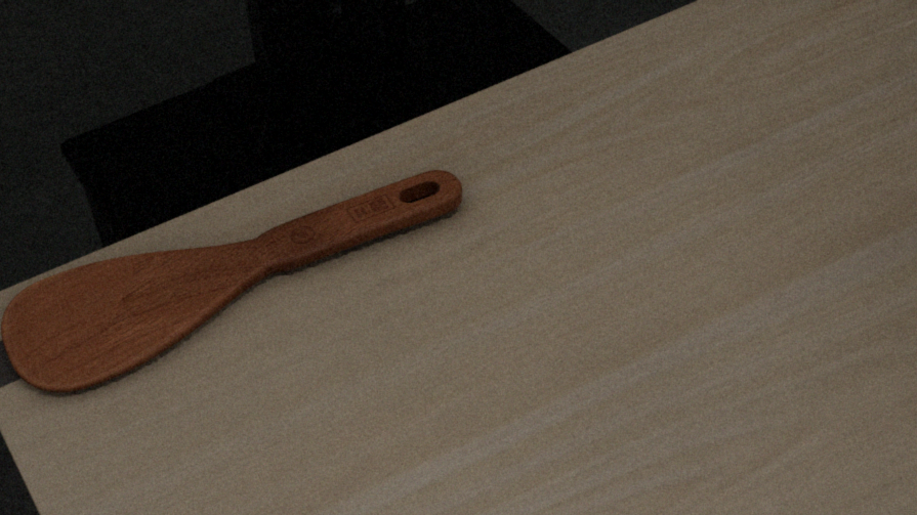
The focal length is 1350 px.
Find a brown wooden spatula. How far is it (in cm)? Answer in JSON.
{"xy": [82, 346], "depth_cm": 58.6}
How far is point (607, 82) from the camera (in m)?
0.673
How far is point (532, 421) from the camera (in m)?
0.538
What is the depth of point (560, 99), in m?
0.668
